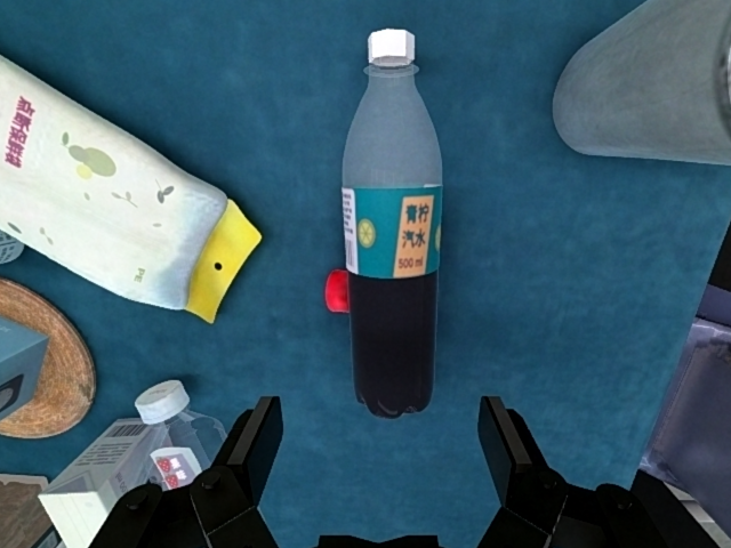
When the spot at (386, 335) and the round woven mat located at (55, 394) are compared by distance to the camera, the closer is the spot at (386, 335).
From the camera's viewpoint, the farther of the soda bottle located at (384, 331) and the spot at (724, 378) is the spot at (724, 378).
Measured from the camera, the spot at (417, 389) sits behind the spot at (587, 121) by 41 millimeters.
